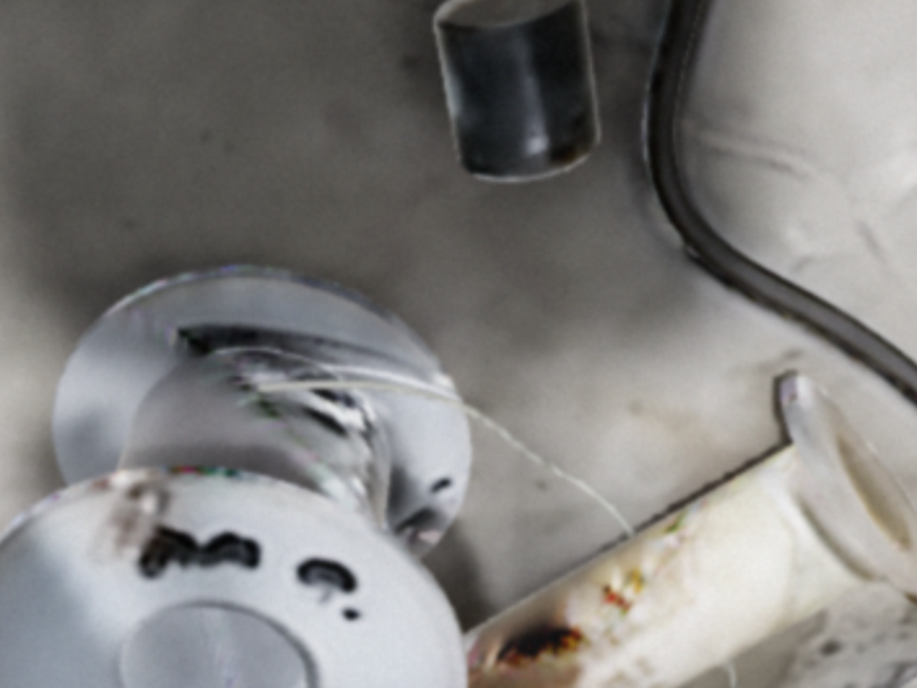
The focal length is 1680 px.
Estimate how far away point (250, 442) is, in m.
0.18
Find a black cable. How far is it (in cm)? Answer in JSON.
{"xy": [663, 167], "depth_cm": 17.7}
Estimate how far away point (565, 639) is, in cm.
20.4
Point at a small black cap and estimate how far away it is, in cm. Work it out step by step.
Location: (523, 76)
Edge pixels: (446, 91), (592, 66)
Size in the image = sqrt((592 - 446)**2 + (91 - 66)**2) = 148 px
Physical size ~ 1.4 cm
Distance = focal length * physical size / size in the image = 1680 * 1.4 / 148 = 15.9 cm
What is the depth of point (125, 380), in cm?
19.7
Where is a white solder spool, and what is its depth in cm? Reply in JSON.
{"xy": [258, 401], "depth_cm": 18.6}
